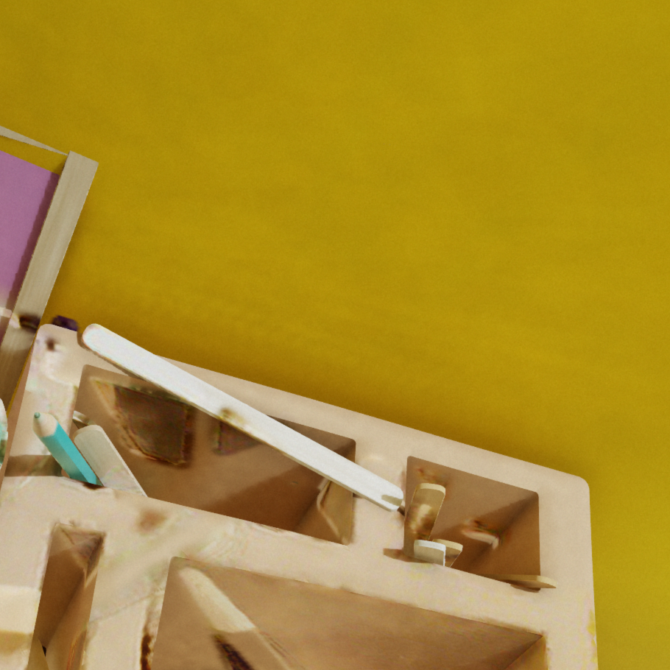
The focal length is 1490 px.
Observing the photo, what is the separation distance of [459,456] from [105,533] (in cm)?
13.6

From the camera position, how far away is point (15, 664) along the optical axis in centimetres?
42.8

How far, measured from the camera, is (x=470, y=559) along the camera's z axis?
58.3cm

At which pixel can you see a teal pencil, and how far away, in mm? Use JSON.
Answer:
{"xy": [71, 467], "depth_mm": 458}

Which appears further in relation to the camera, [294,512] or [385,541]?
[294,512]

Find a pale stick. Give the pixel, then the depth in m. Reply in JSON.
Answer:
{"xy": [93, 448], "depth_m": 0.483}

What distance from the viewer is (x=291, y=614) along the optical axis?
0.499m

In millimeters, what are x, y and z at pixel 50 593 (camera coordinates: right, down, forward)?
(-95, 87, 499)

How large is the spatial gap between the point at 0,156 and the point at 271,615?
17.5 centimetres

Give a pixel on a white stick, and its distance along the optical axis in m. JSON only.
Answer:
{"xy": [341, 476], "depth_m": 0.506}

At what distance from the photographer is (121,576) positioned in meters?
0.456

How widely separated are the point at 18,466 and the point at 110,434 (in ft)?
0.229

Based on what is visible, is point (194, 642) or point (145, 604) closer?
point (145, 604)

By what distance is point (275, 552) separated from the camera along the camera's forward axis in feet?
1.577

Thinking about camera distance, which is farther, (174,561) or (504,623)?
(504,623)

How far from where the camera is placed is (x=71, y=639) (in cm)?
47.6

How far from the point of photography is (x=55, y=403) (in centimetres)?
48.2

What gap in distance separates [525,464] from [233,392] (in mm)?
113

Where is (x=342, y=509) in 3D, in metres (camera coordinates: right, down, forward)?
(0.003, 0.060, 0.515)

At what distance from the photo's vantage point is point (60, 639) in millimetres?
504
